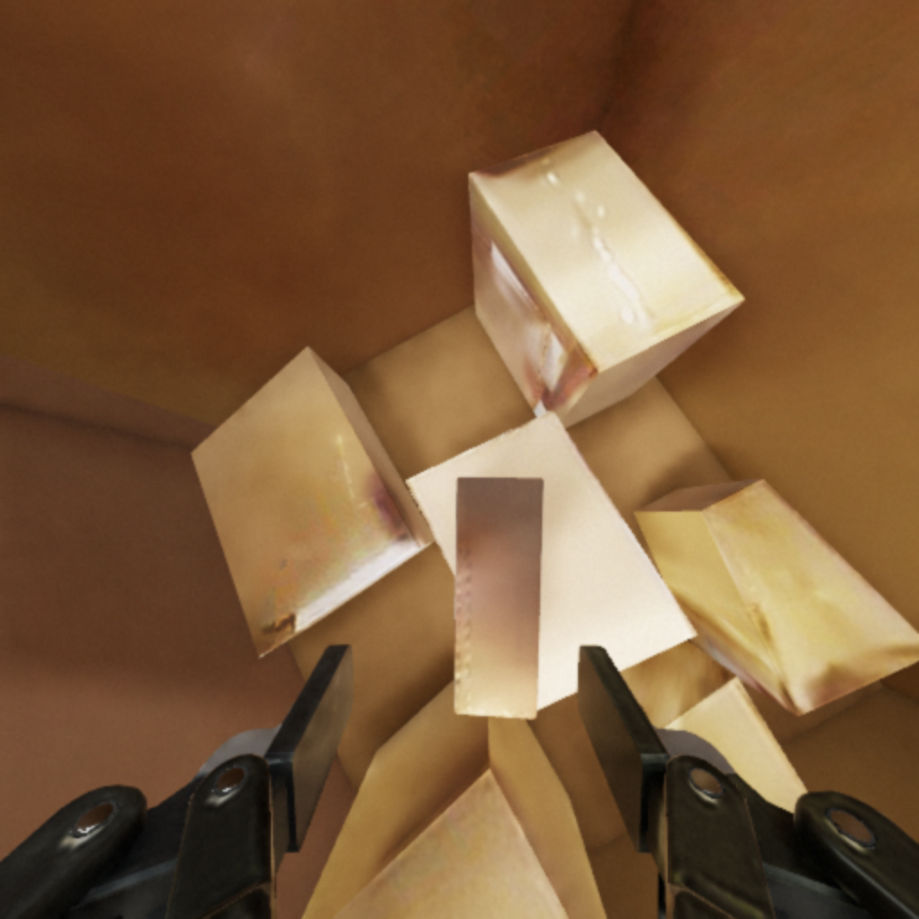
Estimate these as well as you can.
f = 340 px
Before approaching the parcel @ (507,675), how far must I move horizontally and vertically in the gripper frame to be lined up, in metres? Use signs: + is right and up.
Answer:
[0.024, -0.055]
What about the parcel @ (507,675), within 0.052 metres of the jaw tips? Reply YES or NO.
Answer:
NO
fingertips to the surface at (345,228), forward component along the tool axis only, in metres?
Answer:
0.196
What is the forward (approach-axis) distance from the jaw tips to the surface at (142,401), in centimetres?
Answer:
24.2
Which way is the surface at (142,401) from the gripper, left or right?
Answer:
left
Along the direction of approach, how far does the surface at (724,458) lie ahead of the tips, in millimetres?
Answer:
297
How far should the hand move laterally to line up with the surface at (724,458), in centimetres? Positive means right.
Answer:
31.6
